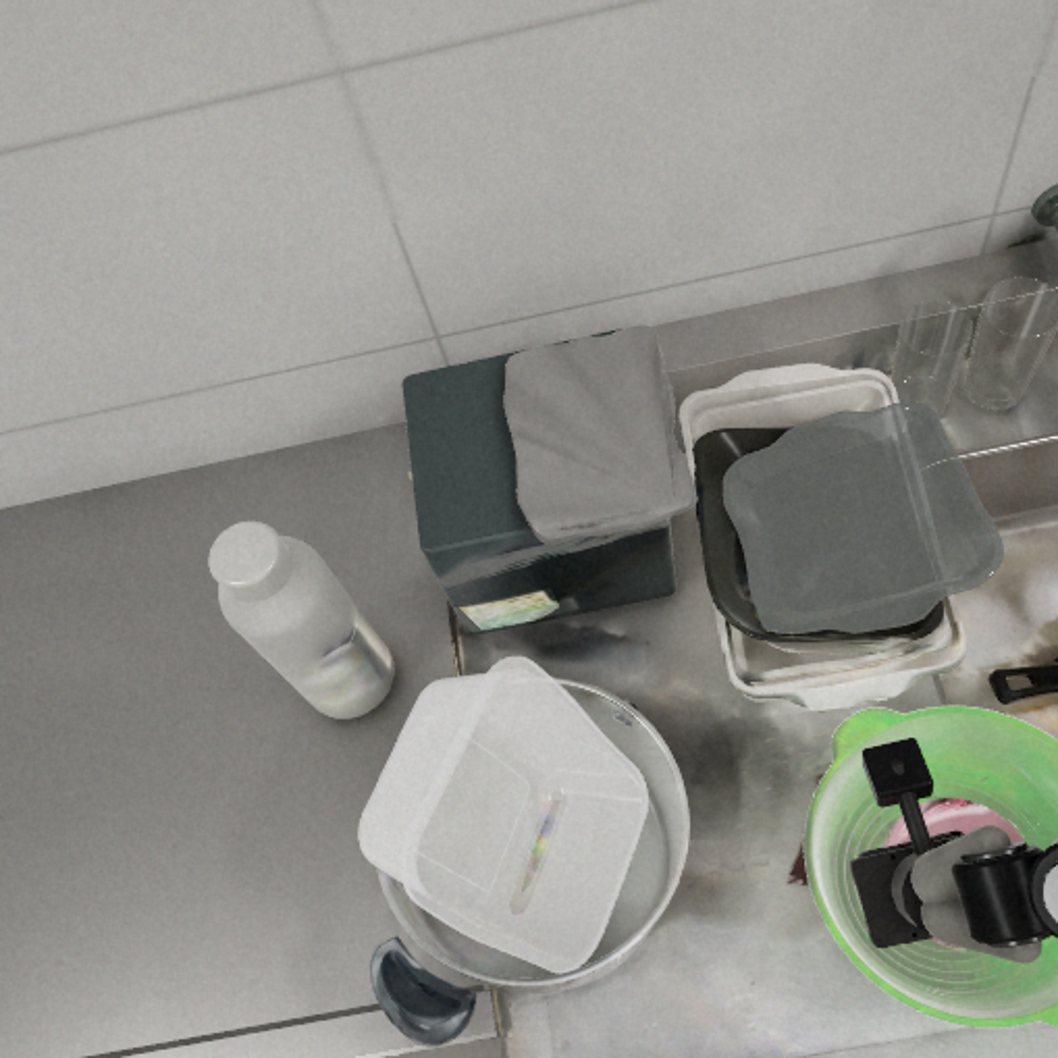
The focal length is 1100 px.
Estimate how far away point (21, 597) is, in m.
1.216
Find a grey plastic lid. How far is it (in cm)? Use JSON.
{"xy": [874, 491], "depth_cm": 103.3}
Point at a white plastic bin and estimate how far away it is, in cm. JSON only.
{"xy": [493, 774], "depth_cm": 98.3}
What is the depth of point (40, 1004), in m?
1.018
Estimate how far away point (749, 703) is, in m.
1.057
